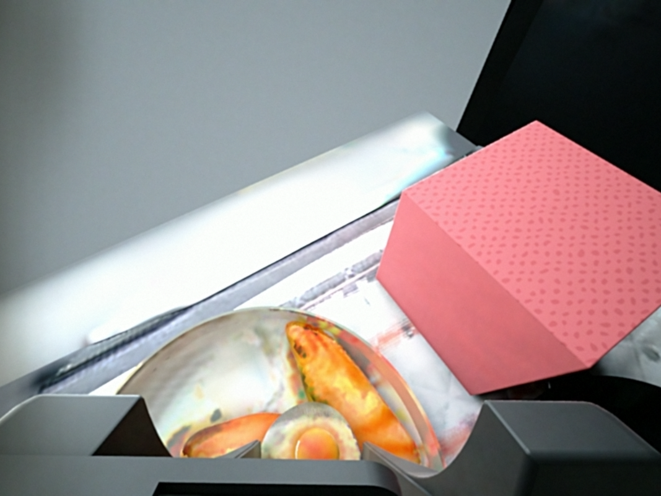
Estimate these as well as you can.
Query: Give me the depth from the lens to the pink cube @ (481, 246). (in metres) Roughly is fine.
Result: Approximately 0.13 metres
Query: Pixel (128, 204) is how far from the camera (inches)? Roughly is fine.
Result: Approximately 10 inches
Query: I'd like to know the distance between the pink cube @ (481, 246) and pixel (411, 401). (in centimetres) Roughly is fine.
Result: Approximately 9 centimetres
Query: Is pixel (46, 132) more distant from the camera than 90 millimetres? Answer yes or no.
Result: Yes
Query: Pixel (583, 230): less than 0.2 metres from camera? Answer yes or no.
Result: Yes
